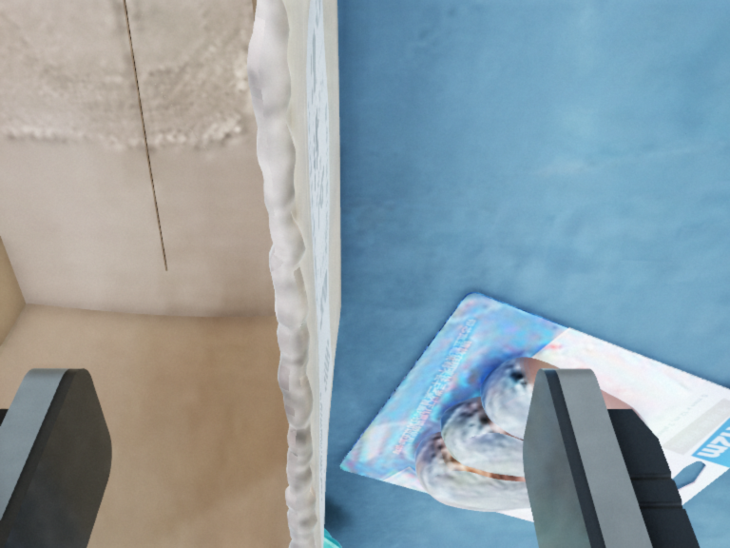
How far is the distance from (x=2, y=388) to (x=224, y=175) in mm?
110

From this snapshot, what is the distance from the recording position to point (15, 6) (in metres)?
0.23

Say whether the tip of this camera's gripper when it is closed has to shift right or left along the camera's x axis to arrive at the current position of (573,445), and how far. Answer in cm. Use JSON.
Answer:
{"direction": "right", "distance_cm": 3.2}

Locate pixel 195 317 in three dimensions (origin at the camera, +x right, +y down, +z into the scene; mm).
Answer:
(-68, 17, 309)

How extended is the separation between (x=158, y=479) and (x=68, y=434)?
0.16 m

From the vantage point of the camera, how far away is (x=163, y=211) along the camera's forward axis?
0.28 m

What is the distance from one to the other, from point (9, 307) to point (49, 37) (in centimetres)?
10.9

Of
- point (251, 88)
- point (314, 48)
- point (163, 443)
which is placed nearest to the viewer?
point (251, 88)

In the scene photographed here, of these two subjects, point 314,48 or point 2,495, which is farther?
point 314,48

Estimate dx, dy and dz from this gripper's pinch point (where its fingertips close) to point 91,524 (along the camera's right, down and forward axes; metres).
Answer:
(-0.031, 0.015, -0.002)

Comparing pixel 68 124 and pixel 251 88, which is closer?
pixel 251 88

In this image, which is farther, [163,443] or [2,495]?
[163,443]

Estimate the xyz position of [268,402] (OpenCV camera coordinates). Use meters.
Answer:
(-0.034, 0.046, 0.276)

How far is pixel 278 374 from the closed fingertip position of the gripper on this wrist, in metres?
0.008

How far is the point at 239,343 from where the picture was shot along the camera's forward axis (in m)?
0.30

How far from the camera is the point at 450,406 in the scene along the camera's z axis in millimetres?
347

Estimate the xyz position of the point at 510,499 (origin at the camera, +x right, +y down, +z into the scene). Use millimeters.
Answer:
(67, 104, 358)

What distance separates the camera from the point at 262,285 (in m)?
0.30

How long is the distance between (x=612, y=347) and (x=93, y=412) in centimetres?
25.7

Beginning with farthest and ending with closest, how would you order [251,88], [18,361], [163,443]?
[18,361] > [163,443] > [251,88]

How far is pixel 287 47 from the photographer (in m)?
0.08

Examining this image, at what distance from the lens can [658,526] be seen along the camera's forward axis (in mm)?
89

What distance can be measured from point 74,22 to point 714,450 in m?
0.33

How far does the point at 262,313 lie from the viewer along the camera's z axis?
309 mm

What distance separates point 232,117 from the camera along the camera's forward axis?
0.832 ft

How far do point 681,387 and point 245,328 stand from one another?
19.0cm

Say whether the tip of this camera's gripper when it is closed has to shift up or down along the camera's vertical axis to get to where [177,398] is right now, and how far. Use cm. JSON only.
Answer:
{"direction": "down", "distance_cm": 2.4}
